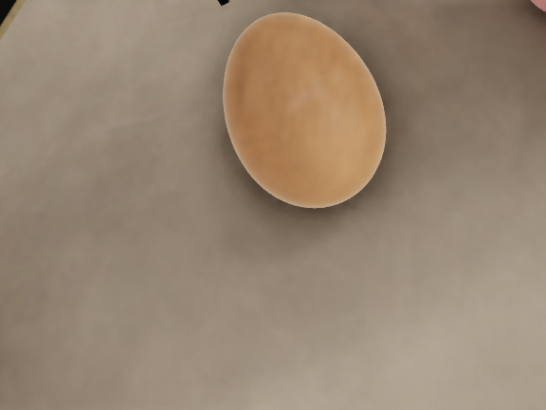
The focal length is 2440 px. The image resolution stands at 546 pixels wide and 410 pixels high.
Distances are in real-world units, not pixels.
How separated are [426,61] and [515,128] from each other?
0.03 metres

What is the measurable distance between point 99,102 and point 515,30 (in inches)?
4.38

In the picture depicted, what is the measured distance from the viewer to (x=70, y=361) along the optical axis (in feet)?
2.06

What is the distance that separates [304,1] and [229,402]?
10.8cm

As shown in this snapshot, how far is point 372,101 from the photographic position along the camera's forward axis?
608mm

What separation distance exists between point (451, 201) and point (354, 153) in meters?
0.04

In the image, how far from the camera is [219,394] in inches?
24.65

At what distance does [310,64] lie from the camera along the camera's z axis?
1.975 ft

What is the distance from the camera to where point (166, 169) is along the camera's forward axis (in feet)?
2.09

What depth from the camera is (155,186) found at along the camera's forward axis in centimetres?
63.6

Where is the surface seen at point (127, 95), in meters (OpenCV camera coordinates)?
(-0.038, -0.029, 0.640)

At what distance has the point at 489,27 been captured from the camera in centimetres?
64.2

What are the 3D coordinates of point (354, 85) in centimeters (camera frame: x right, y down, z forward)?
(2.0, -3.0, 60.4)

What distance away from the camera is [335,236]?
633 millimetres

